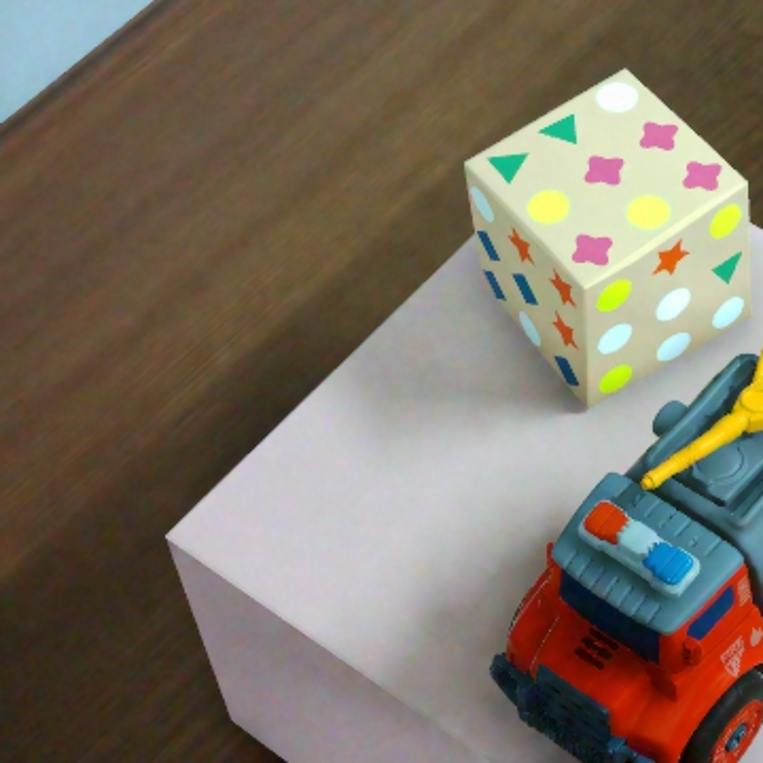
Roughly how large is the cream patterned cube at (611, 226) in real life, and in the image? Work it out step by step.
True size ≈ 7.7 cm
Endpoints: (546, 114), (686, 353)
Apparent size = √((686 - 546)² + (353 - 114)²) = 277 px
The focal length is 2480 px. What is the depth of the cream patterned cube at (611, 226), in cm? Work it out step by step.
Distance = focal length · true size / apparent size = 2480 · 7.7 / 277 = 68.9 cm
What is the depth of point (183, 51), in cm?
92.3
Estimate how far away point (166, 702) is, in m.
0.761
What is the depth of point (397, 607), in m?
0.657
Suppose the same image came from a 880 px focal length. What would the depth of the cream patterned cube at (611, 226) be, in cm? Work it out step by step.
Distance = focal length · true size / apparent size = 880 · 7.7 / 277 = 24.5 cm
